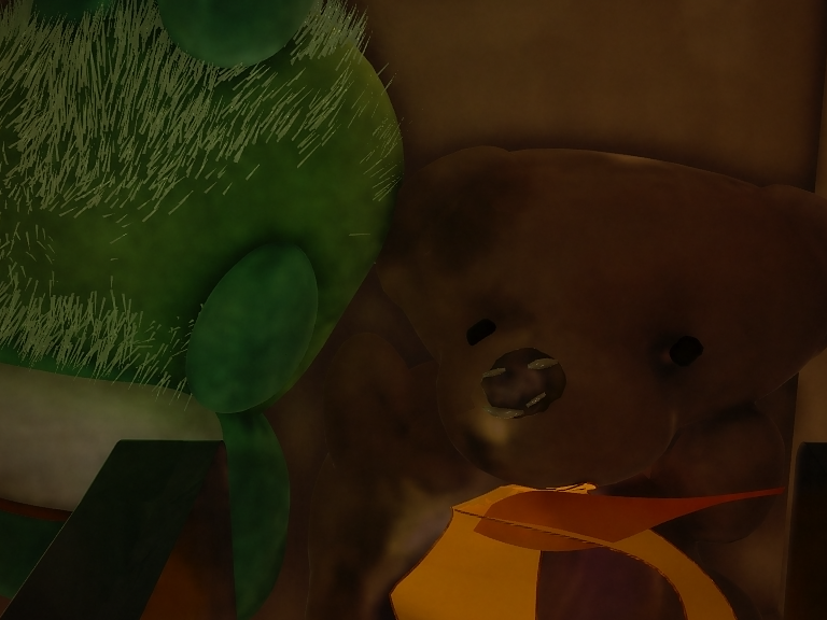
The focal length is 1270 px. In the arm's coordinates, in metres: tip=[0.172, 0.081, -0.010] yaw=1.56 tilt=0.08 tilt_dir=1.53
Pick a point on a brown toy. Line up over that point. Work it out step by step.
Brown toy: at (491, 453)
Going straight down, the gripper lands at: (490, 463)
Gap right in the picture ~ 0.000 m
Gap up in the picture ~ 0.002 m
Picture right, in the arm's axes = (cos(yaw), sin(yaw)) = (cos(1.56), sin(1.56)) = (0.011, 1.000)
Picture up, in the arm's axes = (-sin(yaw), cos(yaw)) = (-1.000, 0.011)
Move = gap right * picture right + gap up * picture up = 0.000 * (0.011, 1.000) + 0.002 * (-1.000, 0.011) = (-0.002, 0.000) m
New position = tip + move = (0.172, 0.081) + (-0.002, 0.000) = (0.170, 0.081) m
Distance to move = sqrt((-0.002)**2 + 0.000**2) = 0.002 m
Lined up before the move (within 0.02 m)? 0.002 < 0.02, so yes
